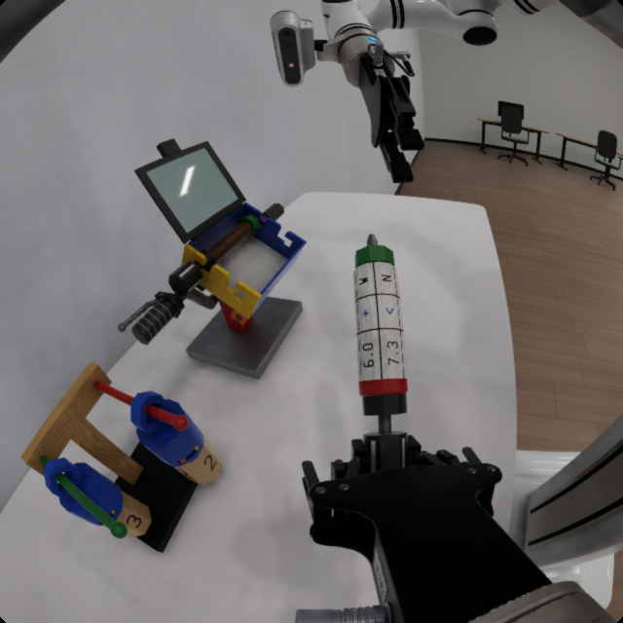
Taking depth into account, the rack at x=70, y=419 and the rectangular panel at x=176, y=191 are 257mm apart.
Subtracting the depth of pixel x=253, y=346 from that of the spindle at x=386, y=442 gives -257mm.
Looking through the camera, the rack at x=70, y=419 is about 196mm away.
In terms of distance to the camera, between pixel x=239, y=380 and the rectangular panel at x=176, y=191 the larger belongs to pixel x=239, y=380.
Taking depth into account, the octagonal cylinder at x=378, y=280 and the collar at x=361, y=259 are 21mm apart.
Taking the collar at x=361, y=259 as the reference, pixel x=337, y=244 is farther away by 458mm.
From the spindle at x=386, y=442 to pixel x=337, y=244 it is 546mm.
